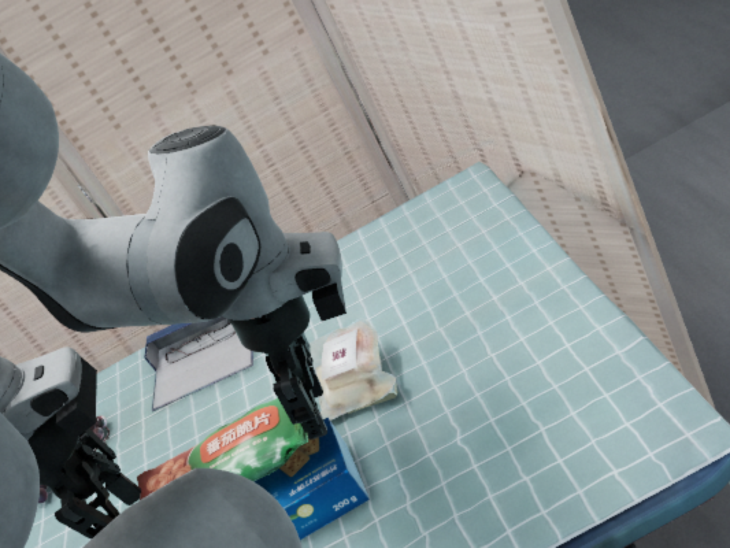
Let me know the depth of the eyeglasses at (171, 358).
=> 1.355 m
Let me know the depth of pixel (415, 514).
=> 0.942 m
Let me know the depth of pixel (208, 517).
=> 0.479 m
Let me know the depth of pixel (549, 13).
=> 1.286 m
Let me know the depth of pixel (296, 406).
=> 0.901 m
Let me know the depth of pixel (117, 482).
=> 0.994 m
Quick one: depth of pixel (659, 300)?
=> 1.564 m
How far is pixel (225, 29) from me, looking through this camera?
=> 1.527 m
